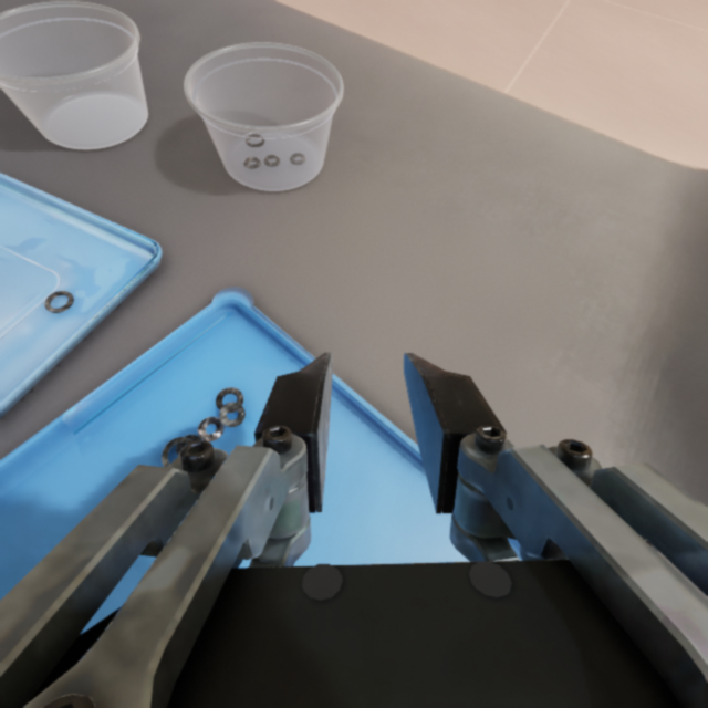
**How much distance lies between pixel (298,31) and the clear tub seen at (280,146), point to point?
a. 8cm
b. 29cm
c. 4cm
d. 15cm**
b

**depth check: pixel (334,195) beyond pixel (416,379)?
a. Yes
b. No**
a

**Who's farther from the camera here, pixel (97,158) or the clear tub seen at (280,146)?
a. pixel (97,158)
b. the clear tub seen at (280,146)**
a

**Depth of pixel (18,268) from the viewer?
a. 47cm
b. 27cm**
b

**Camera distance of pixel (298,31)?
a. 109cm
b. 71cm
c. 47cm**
c

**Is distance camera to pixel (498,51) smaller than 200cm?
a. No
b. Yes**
b

